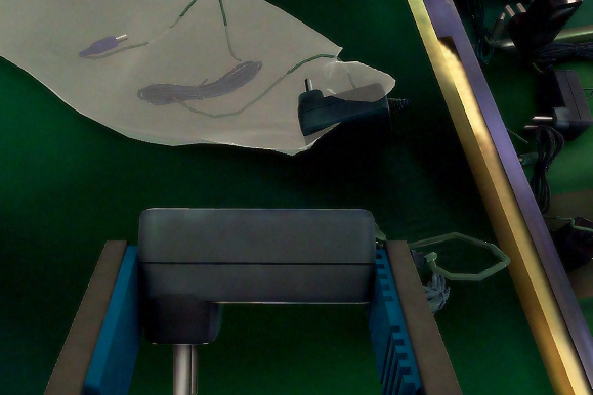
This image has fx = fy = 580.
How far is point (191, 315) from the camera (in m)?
0.147
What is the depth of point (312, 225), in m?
0.147
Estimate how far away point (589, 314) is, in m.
0.493
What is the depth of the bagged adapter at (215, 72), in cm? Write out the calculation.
Real size ≈ 29.5 cm
Edge pixels: (2, 56), (394, 86)
Size in pixels = √((394 - 2)² + (86 - 56)²) = 393 px
Distance = focal length · real size / size in pixels = 580 · 29.5 / 393 = 43.5 cm
